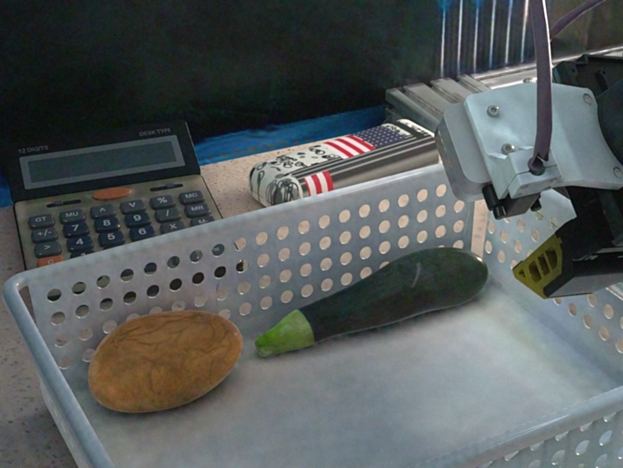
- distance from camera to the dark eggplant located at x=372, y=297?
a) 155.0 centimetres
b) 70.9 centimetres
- b
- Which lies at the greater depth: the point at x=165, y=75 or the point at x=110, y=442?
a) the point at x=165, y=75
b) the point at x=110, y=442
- a
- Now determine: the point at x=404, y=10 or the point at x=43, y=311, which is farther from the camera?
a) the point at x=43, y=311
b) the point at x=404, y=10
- b
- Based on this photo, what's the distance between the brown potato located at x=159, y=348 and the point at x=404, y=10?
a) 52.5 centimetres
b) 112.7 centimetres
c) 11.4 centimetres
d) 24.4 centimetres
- a
